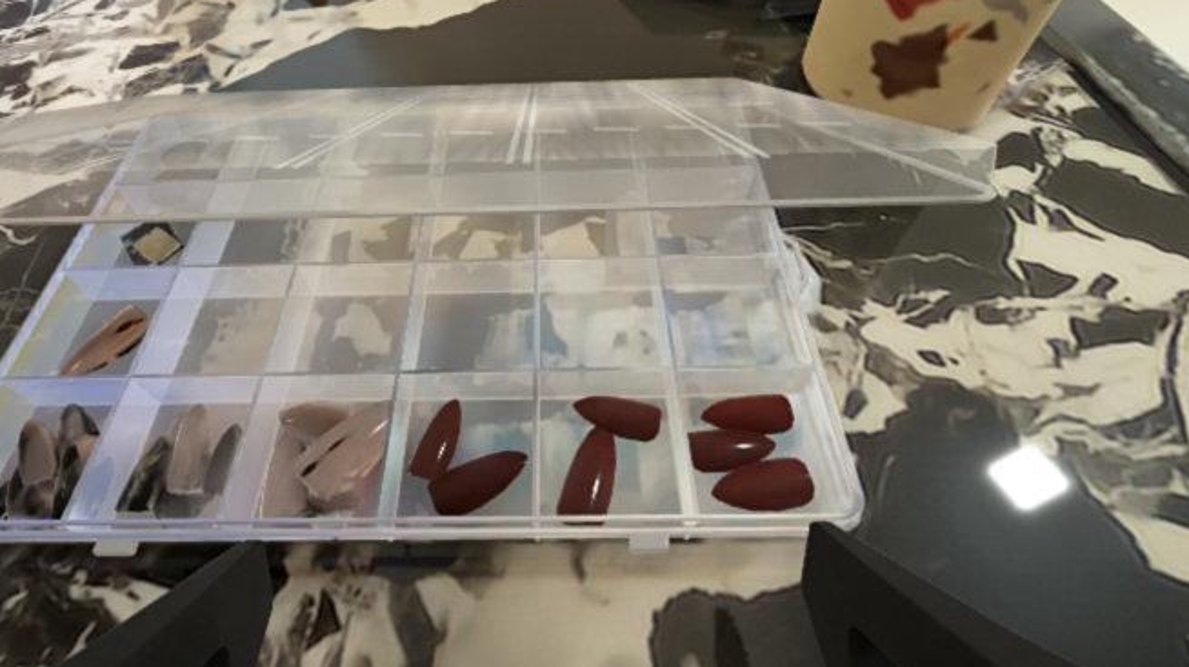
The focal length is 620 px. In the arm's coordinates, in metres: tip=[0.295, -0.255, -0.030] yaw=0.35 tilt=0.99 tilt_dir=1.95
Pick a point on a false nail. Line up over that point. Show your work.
False nail: at (153, 484)
Going straight down, the gripper lands at: (542, 600)
Gap right in the picture ≈ -0.090 m
Gap up in the picture ≈ 0.025 m
Picture right, in the arm's axes = (cos(yaw), sin(yaw)) = (cos(0.35), sin(0.35)) = (0.939, 0.343)
Picture up, in the arm's axes = (-sin(yaw), cos(yaw)) = (-0.343, 0.939)
Move = gap right × picture right + gap up × picture up = -0.090 × (0.939, 0.343) + 0.025 × (-0.343, 0.939) = (-0.093, -0.007) m
Target = tip + move = (0.295, -0.255) + (-0.093, -0.007) = (0.202, -0.262) m
Distance to move = √((-0.093)² + (-0.007)²) = 0.093 m
Already lined up (within 0.02 m)? 0.093 ≥ 0.02, so no
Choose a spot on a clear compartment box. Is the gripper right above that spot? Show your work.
Clear compartment box: at (526, 275)
Going straight down, the gripper lands at: (542, 600)
Gap right in the picture ≈ -0.002 m
Gap up in the picture ≈ 0.079 m
Picture right, in the arm's axes = (cos(yaw), sin(yaw)) = (cos(0.35), sin(0.35)) = (0.939, 0.343)
Picture up, in the arm's axes = (-sin(yaw), cos(yaw)) = (-0.343, 0.939)
Move = gap right × picture right + gap up × picture up = -0.002 × (0.939, 0.343) + 0.079 × (-0.343, 0.939) = (-0.029, 0.073) m
Target = tip + move = (0.295, -0.255) + (-0.029, 0.073) = (0.266, -0.182) m
Distance to move = √((-0.029)² + 0.073²) = 0.079 m
Lined up (within 0.02 m)? 0.079 ≥ 0.02, so no
